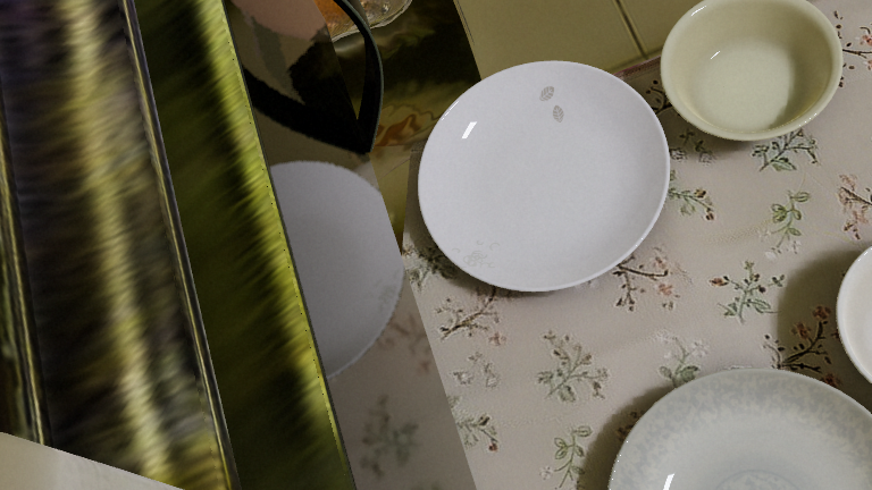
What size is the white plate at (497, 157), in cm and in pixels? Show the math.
Actual size ≈ 16.8 cm
Edge pixels: (417, 176), (669, 176)
Size in the image = 669 - 417 = 252 px
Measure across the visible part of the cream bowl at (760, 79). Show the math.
Actual size ≈ 11.1 cm
Edge pixels: (659, 70), (842, 70)
Size in the image = 842 - 659 = 183 px
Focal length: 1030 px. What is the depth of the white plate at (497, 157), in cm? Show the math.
Distance = focal length · actual size / size in the image = 1030 · 16.8 / 252 = 68.7 cm
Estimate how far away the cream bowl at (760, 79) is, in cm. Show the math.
Distance = focal length · actual size / size in the image = 1030 · 11.1 / 183 = 62.5 cm
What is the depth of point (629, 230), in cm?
66.3
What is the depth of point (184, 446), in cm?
30.9
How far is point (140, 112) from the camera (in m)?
0.359
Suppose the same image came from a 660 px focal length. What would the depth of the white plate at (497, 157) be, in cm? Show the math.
Distance = focal length · actual size / size in the image = 660 · 16.8 / 252 = 44.0 cm
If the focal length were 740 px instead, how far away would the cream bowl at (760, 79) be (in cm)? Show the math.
Distance = focal length · actual size / size in the image = 740 · 11.1 / 183 = 44.9 cm
